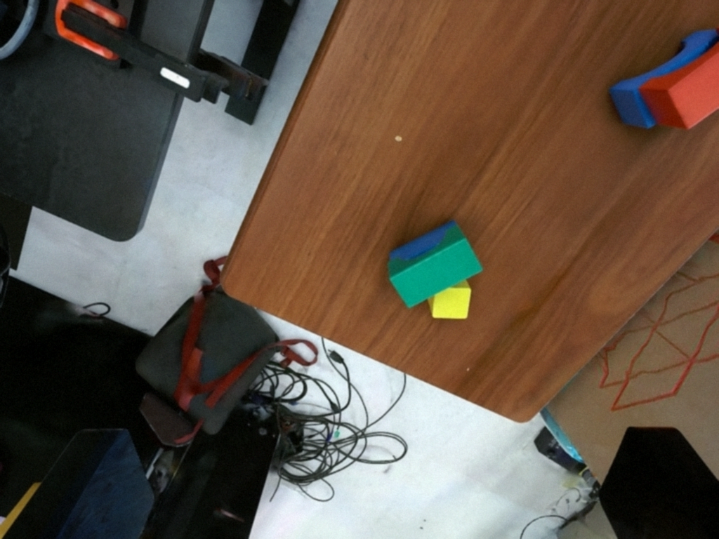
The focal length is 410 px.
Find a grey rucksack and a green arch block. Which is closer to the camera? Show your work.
Grey rucksack: at (208, 368), depth ≈ 108.5 cm
Green arch block: at (441, 266), depth ≈ 28.4 cm
Comparison: 28.4 < 108.5
Closer to the camera: green arch block
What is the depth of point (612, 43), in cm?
27.6
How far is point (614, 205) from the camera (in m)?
0.33
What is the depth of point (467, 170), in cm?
31.4
